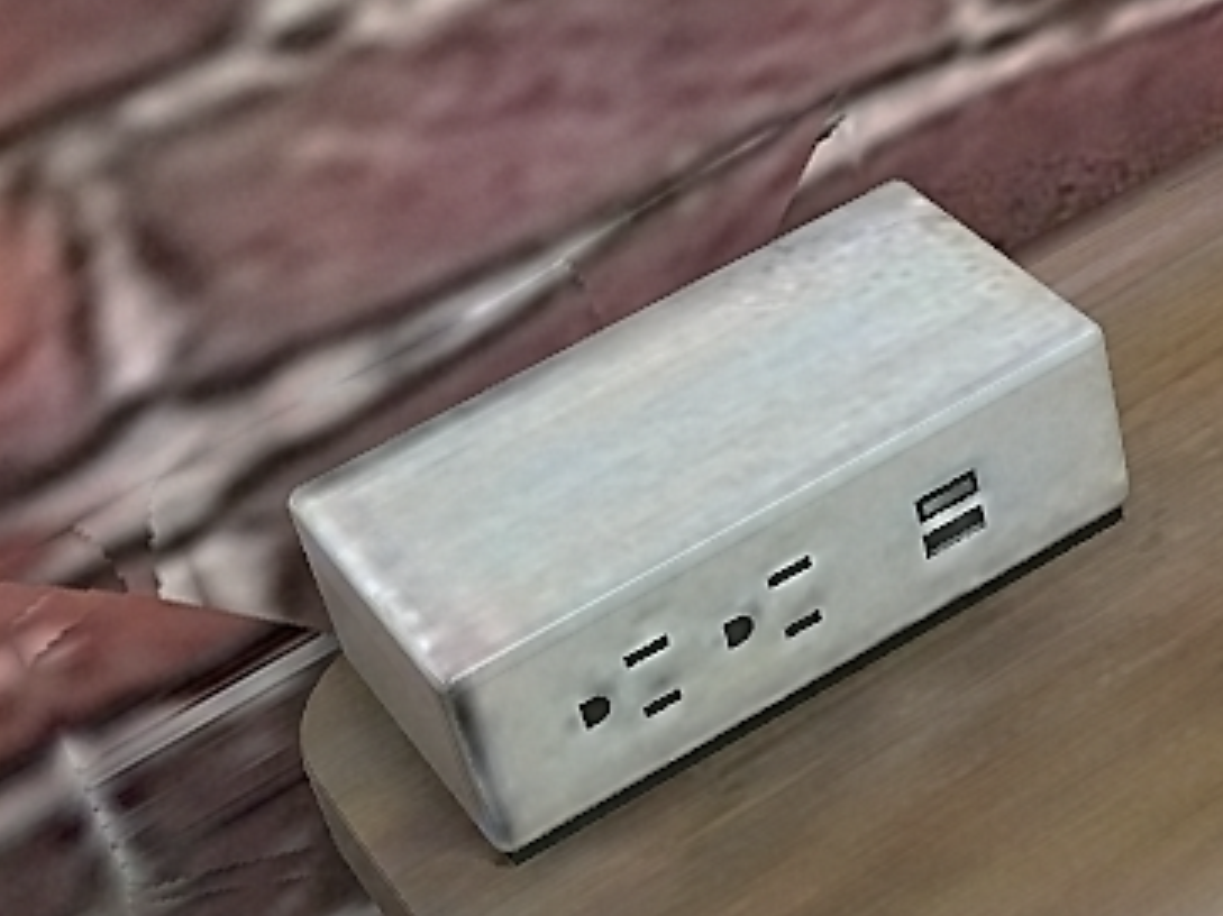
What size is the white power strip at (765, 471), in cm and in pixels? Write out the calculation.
Real size ≈ 14.5 cm
Edges: (377, 694), (1064, 301)
Size in pixels = √((1064 - 377)² + (694 - 301)²) = 791 px
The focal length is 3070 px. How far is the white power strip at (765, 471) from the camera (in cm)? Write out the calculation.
Distance = focal length · real size / size in pixels = 3070 · 14.5 / 791 = 56.3 cm
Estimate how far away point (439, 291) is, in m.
0.583
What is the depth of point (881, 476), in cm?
54.9
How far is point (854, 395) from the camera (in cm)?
55.9
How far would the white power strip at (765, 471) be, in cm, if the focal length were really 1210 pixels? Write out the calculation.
Distance = focal length · real size / size in pixels = 1210 · 14.5 / 791 = 22.2 cm
